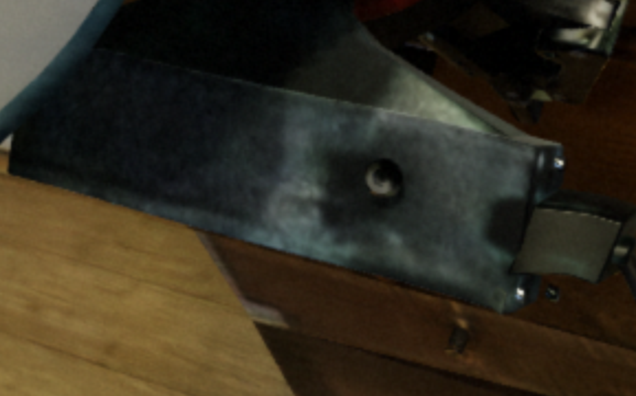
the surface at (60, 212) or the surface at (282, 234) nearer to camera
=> surface at (282, 234)
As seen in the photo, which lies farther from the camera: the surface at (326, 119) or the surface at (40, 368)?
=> surface at (40, 368)
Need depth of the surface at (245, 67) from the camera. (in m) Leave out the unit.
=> 0.262
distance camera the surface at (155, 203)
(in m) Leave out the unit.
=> 0.272
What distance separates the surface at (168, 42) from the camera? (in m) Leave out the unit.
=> 0.271
